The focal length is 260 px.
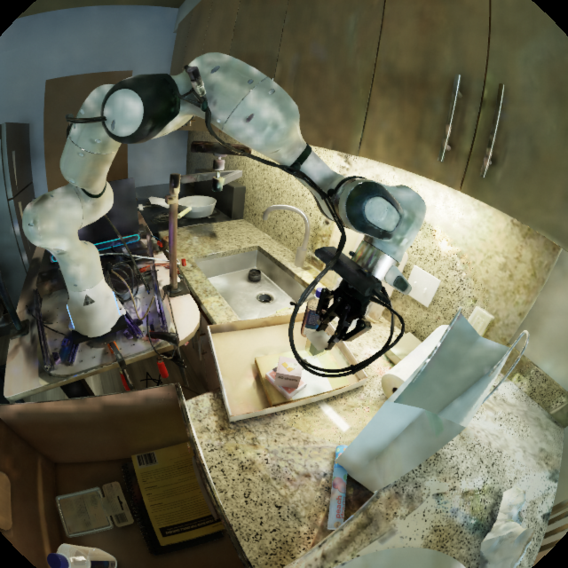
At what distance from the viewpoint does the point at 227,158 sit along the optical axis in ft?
5.606

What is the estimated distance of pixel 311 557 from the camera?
9.59 inches

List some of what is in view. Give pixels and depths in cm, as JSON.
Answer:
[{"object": "beige box lid", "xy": [270, 335], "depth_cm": 83.5}, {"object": "light blue-grey paper bag", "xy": [440, 405], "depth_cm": 46.4}, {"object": "large blister pack", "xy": [109, 505], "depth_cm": 29.4}]

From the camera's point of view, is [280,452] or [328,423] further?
[328,423]

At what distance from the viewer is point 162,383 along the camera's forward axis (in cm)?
147.2

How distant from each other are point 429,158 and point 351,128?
0.736ft

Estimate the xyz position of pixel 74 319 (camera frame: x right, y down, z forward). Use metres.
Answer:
(-0.562, 0.094, 0.533)

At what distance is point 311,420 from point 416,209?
541 mm

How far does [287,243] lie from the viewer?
1403 mm

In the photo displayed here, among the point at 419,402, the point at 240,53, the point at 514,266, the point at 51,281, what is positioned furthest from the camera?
the point at 240,53

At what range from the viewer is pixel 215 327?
788mm

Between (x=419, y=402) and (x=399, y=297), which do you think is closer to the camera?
(x=419, y=402)

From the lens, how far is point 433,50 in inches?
12.70

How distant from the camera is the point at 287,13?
558 millimetres

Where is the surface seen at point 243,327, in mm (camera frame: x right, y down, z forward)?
(-132, 143, 832)

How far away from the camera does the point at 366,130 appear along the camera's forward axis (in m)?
0.532

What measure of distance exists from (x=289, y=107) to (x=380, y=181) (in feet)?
2.219

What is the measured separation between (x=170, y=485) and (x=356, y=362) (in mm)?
597
